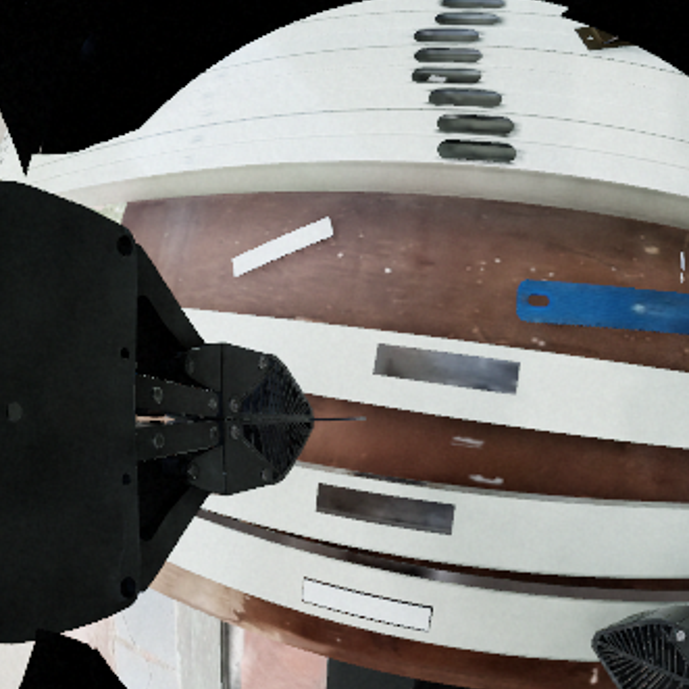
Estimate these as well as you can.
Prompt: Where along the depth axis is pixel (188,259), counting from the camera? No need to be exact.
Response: 13 inches.

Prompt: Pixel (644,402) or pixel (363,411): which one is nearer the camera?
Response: Pixel (644,402).

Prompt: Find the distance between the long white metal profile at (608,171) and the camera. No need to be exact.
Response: 8 inches.

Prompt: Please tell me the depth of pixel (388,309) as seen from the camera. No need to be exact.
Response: 10 inches.

